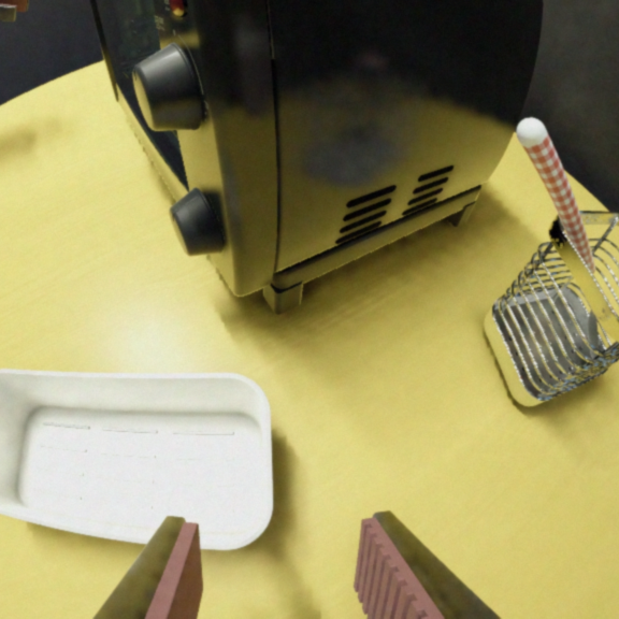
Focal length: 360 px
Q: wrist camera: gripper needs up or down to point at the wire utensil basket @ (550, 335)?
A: up
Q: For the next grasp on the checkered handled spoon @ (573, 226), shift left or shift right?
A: right
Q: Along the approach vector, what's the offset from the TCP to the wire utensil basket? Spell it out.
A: thirteen centimetres
